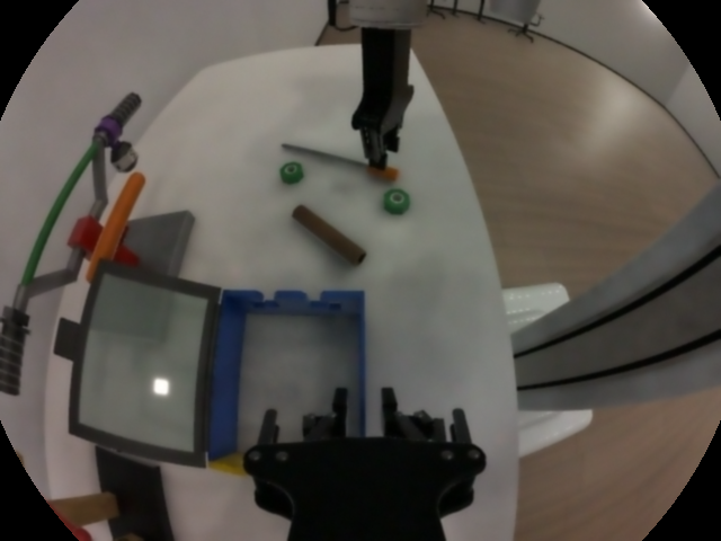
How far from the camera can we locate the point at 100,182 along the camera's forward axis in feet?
0.546

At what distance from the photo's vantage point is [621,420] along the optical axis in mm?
705

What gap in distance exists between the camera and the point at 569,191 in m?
1.308

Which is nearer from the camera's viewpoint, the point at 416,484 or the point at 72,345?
the point at 416,484

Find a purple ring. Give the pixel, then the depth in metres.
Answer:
(119, 151), 0.179 metres

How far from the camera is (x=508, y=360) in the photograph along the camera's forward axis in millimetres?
205

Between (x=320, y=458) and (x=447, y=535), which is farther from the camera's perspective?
(x=447, y=535)

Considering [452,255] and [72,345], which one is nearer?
[72,345]

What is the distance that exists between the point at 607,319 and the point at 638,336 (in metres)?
0.061

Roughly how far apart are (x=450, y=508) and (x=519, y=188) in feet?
5.228

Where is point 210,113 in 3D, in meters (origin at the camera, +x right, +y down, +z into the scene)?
(-0.284, -0.297, 0.392)

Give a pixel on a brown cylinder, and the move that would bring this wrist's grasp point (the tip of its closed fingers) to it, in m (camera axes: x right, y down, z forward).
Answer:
(359, 254), offset (-0.003, -0.090, 0.089)

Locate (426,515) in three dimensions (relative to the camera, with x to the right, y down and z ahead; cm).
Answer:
(1.9, 6.9, 5.2)

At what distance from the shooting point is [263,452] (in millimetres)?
79

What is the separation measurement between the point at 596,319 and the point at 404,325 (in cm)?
31.9

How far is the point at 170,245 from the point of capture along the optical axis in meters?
0.239

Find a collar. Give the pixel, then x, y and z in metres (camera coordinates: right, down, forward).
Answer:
(391, 198), at (0.032, -0.073, 0.267)

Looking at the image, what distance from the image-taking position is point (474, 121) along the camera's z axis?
1.576m

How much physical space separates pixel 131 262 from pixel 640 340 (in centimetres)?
61.2

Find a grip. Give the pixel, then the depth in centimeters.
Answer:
[134, 99], 17.7 centimeters

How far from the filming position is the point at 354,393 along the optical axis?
179 mm
